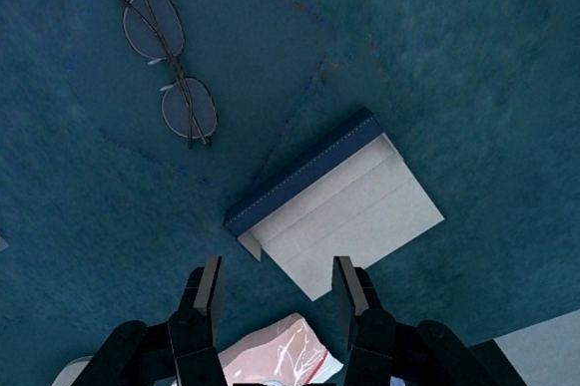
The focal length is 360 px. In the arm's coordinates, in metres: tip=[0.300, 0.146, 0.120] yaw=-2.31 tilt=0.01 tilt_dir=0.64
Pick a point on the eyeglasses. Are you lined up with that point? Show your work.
Eyeglasses: at (187, 114)
Going straight down, the gripper lands at: (275, 164)
Gap right in the picture ≈ -0.074 m
Gap up in the picture ≈ 0.044 m
Picture right, in the arm's axes = (cos(yaw), sin(yaw)) = (cos(-2.31), sin(-2.31)) = (-0.674, -0.739)
Picture up, in the arm's axes = (-sin(yaw), cos(yaw)) = (0.739, -0.674)
Move = gap right · picture right + gap up · picture up = -0.074 · (-0.674, -0.739) + 0.044 · (0.739, -0.674) = (0.082, 0.025) m
New position = tip + move = (0.300, 0.146) + (0.082, 0.025) = (0.382, 0.171) m
Length of the move = √(0.082² + 0.025²) = 0.086 m
Lined up (within 0.02 m)? 0.086 ≥ 0.02, so no
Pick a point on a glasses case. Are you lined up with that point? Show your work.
Glasses case: at (358, 221)
Going straight down, the gripper lands at: (275, 164)
Gap right in the picture ≈ 0.078 m
Gap up in the picture ≈ -0.055 m
Picture right, in the arm's axes = (cos(yaw), sin(yaw)) = (cos(-2.31), sin(-2.31)) = (-0.674, -0.739)
Picture up, in the arm's axes = (-sin(yaw), cos(yaw)) = (0.739, -0.674)
Move = gap right · picture right + gap up · picture up = 0.078 · (-0.674, -0.739) + (-0.055) · (0.739, -0.674) = (-0.093, -0.021) m
New position = tip + move = (0.300, 0.146) + (-0.093, -0.021) = (0.207, 0.125) m
Length of the move = √((-0.093)² + (-0.021)²) = 0.095 m
Lined up (within 0.02 m)? 0.095 ≥ 0.02, so no
